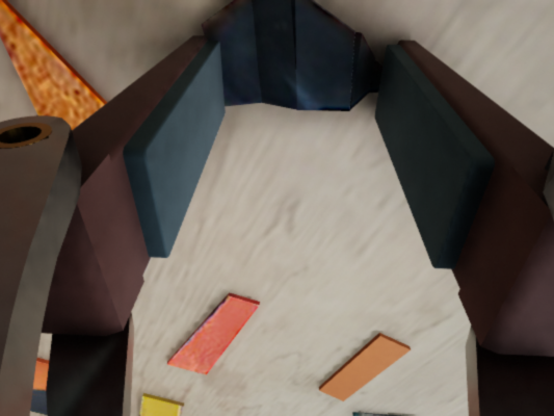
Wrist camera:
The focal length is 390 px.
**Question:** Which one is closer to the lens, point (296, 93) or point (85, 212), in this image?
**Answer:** point (85, 212)

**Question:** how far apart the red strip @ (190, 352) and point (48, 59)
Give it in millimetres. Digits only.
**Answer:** 130

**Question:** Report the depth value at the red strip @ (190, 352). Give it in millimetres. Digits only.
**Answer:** 177

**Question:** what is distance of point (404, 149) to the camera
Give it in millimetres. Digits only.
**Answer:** 77

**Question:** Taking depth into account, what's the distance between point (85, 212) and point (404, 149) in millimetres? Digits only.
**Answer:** 60

